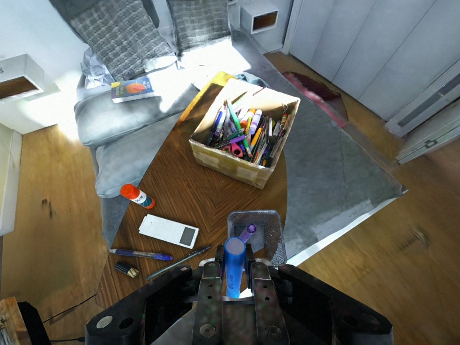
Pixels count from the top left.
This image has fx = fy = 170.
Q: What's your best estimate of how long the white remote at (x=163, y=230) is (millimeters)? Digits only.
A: 129
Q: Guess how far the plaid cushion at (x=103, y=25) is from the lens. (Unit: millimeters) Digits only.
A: 1136
